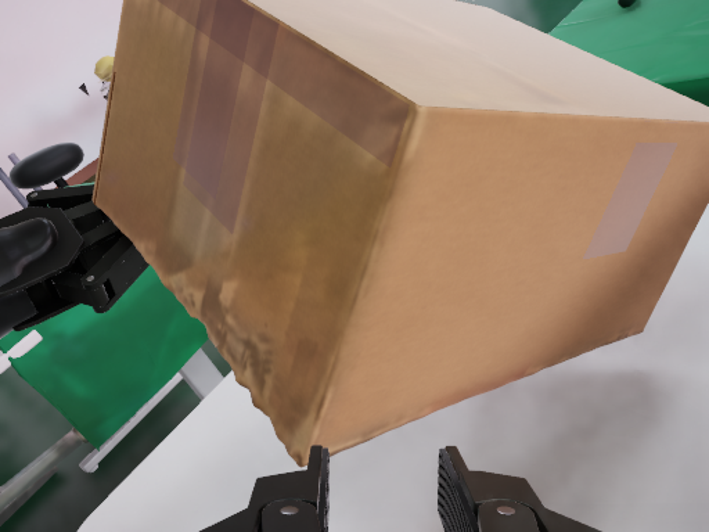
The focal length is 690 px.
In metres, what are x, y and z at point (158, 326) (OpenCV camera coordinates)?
(-0.412, 0.127, 1.462)

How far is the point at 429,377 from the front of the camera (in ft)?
1.104

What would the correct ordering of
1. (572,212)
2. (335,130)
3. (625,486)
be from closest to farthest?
(335,130) → (572,212) → (625,486)

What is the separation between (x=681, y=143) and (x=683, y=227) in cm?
8.7

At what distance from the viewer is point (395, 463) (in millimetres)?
548

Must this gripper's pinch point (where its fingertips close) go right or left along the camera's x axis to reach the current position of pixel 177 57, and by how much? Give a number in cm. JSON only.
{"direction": "left", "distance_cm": 9.6}

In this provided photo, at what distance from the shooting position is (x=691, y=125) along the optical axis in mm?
380

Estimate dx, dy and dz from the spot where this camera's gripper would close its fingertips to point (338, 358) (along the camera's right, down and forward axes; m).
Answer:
(-0.015, -0.025, 0.076)

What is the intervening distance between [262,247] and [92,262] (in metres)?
0.177

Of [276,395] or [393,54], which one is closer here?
[393,54]

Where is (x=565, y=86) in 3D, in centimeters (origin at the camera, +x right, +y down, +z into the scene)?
(10.8, -9.1, 35.4)

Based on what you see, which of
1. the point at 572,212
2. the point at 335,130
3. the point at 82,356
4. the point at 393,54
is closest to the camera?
the point at 335,130

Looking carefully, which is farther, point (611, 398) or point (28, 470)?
point (28, 470)

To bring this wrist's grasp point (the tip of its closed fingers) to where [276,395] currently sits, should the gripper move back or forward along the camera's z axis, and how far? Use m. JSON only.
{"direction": "forward", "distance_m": 0.112}

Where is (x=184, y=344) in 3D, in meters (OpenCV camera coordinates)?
(-0.365, 0.169, 1.496)

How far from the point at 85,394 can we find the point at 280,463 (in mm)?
877

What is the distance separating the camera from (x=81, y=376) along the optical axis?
1357 mm

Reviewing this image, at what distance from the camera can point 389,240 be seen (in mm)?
260

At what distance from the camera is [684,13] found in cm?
108.1

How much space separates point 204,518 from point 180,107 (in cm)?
39.8

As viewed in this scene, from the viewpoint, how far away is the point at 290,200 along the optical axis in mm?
292

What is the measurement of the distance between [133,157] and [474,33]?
0.213 m

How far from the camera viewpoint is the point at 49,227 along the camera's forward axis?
425 millimetres

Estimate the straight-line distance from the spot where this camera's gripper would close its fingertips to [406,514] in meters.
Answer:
0.322

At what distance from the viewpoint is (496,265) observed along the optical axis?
32.1 centimetres

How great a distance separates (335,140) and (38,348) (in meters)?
1.217

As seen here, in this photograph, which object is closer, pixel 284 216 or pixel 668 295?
pixel 284 216
